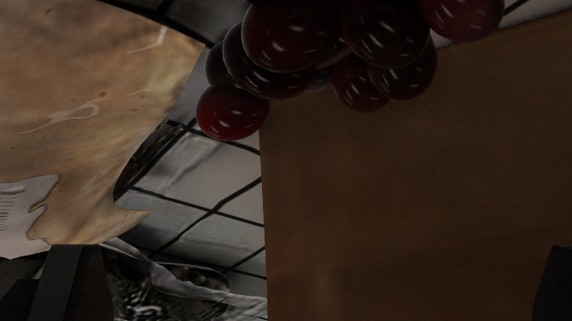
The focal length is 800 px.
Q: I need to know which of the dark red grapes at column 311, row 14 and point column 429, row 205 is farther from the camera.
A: Point column 429, row 205
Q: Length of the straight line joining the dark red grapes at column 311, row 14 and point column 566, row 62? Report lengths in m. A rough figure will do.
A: About 0.08 metres
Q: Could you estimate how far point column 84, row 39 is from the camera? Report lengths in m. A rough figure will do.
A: About 0.19 metres
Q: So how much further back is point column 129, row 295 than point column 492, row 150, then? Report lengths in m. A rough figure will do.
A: About 0.12 metres
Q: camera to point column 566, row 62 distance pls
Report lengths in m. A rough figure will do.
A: About 0.22 metres
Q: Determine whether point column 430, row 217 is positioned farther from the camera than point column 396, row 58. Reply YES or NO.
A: YES
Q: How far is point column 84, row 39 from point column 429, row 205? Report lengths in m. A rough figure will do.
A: About 0.10 metres
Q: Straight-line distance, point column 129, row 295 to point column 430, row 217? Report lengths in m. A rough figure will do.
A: About 0.17 metres
